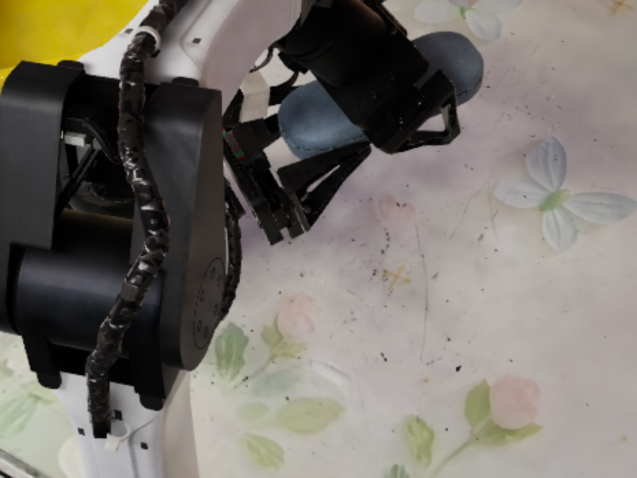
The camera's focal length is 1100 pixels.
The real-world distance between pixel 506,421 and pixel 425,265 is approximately fifteen centimetres.
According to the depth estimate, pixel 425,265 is ninety-two centimetres from the camera.
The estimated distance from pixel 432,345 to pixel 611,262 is seventeen centimetres.
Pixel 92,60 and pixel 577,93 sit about sixty-three centimetres from each other.
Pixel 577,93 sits one hundred one centimetres from the camera.
